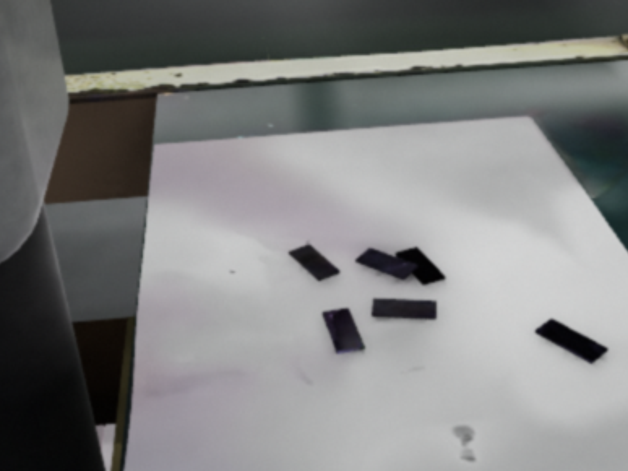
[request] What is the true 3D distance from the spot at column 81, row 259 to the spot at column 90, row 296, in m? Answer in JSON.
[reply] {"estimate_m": 0.151}
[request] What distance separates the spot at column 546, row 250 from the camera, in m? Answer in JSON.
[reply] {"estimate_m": 0.609}
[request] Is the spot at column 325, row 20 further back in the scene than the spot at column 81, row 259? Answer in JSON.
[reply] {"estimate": false}
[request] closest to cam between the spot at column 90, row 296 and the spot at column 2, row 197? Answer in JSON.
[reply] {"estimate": "spot at column 2, row 197"}
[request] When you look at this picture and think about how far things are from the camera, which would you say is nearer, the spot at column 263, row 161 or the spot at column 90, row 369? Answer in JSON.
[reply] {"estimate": "spot at column 263, row 161"}
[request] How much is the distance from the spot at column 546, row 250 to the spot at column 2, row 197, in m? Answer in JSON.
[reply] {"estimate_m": 0.378}
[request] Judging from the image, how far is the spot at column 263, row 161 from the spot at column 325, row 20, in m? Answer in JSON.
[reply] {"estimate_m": 0.367}
